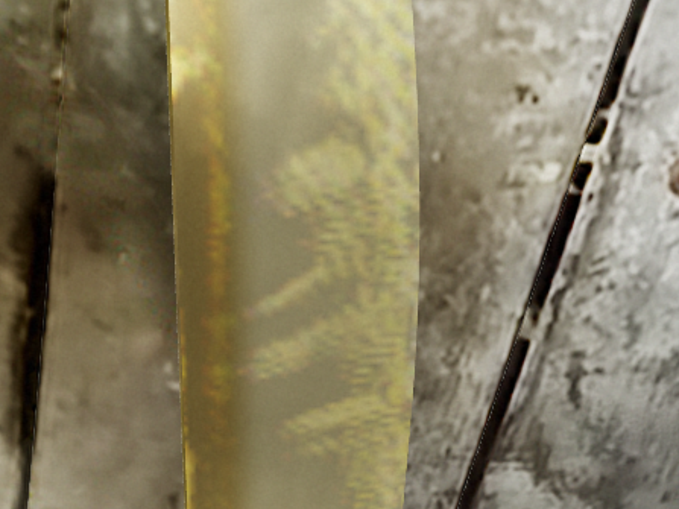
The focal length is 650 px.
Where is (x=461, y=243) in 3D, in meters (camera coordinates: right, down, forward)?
(0.021, -0.001, 0.115)

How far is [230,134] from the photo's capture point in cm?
5.2

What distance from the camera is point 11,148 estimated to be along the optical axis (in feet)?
0.340

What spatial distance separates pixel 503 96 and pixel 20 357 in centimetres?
9.4

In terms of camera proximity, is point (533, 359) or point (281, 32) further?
point (533, 359)

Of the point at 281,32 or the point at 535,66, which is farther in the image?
the point at 535,66

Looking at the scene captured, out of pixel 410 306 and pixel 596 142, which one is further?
pixel 596 142

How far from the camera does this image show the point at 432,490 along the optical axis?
12.6 cm

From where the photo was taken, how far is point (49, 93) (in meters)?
0.103

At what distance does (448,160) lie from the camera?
0.367ft

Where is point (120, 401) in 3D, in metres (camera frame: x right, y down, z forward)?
(-0.040, 0.028, 0.115)

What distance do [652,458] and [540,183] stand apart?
0.063m

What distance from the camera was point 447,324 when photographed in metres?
0.119

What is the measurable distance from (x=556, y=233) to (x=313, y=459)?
0.246ft

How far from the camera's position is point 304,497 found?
0.061 m

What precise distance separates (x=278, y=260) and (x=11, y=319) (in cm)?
7.6

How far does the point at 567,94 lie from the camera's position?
0.367 feet
